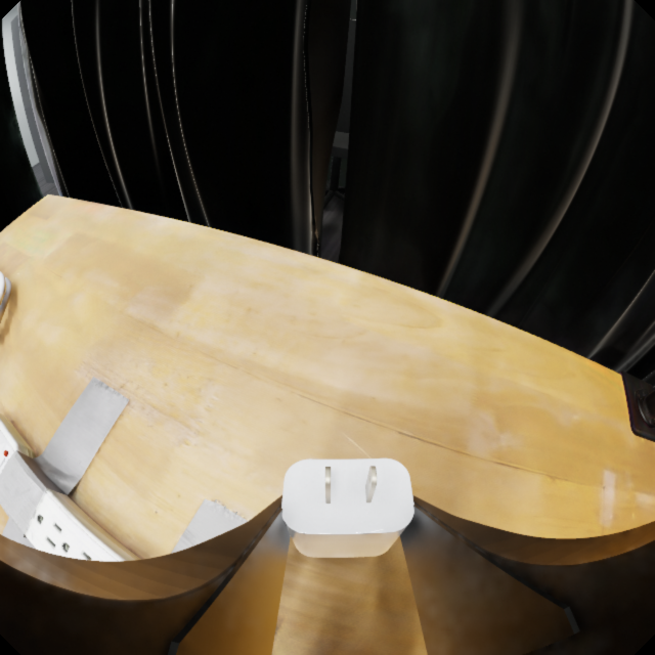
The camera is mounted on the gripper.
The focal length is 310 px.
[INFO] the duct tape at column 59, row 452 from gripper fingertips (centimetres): 22
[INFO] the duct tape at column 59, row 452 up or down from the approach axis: down
